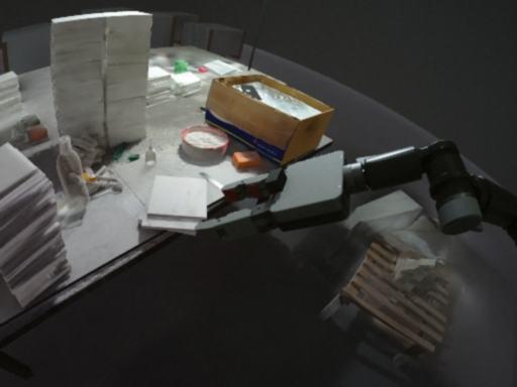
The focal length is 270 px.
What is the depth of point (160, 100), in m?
1.199
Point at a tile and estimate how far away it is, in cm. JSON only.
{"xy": [17, 230], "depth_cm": 31.5}
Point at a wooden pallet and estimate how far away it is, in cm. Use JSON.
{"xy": [419, 346], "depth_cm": 106.1}
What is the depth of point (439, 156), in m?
0.303
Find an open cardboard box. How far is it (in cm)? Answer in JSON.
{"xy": [254, 116], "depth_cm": 93.5}
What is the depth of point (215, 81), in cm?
97.8
